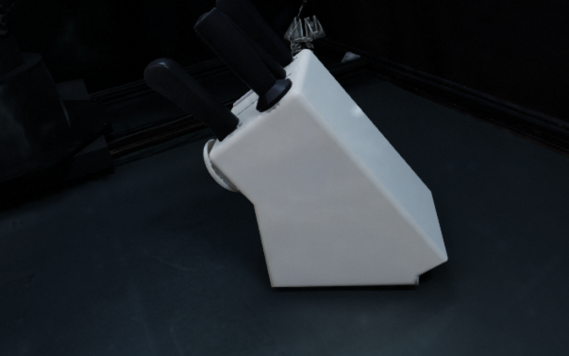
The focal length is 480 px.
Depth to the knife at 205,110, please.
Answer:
0.26 metres
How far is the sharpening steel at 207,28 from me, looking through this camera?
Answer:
0.23 metres
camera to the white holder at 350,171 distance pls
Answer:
0.26 metres
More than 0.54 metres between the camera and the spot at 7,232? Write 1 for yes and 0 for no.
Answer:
0
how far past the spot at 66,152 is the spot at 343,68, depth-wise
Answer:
0.15 metres
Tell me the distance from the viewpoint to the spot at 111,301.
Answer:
0.33 metres
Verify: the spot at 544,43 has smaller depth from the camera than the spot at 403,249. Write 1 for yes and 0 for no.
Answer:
0
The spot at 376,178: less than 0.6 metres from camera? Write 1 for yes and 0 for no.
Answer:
1
